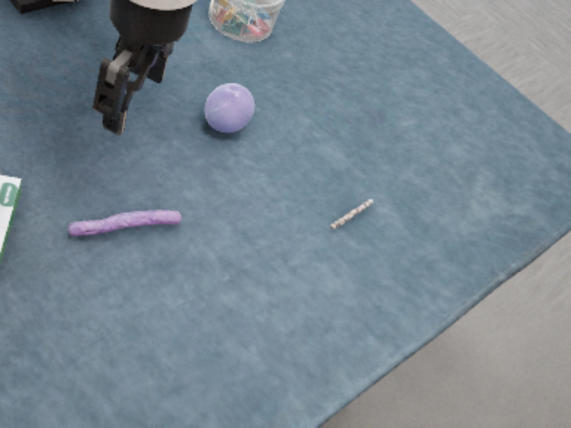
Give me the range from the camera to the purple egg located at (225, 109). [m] 0.92
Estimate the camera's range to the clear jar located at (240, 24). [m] 1.06
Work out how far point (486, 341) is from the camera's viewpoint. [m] 1.85
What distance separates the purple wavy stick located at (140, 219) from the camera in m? 0.83
